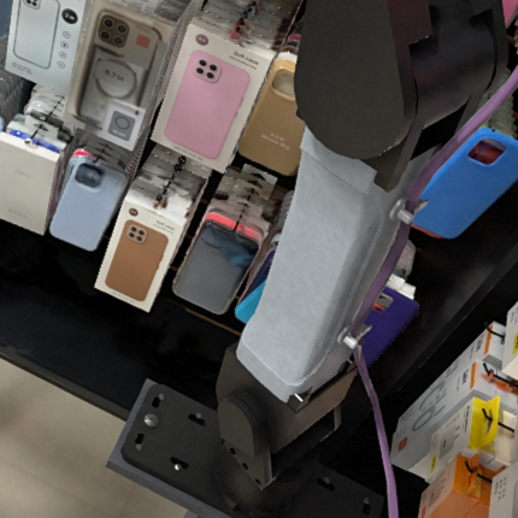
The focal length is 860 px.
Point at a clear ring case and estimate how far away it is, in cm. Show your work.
Position in the image: (122, 68)
Edges: (79, 50), (158, 76)
Size in the image = sqrt((158 - 79)^2 + (76 - 50)^2) = 83 px
True size ≈ 10.1 cm
Distance = focal length * true size / size in the image = 860 * 10.1 / 83 = 104.7 cm
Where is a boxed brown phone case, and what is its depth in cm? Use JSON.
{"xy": [149, 237], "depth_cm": 118.8}
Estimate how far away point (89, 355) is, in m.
1.580
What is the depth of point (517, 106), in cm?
115.0
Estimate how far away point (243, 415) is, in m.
0.557
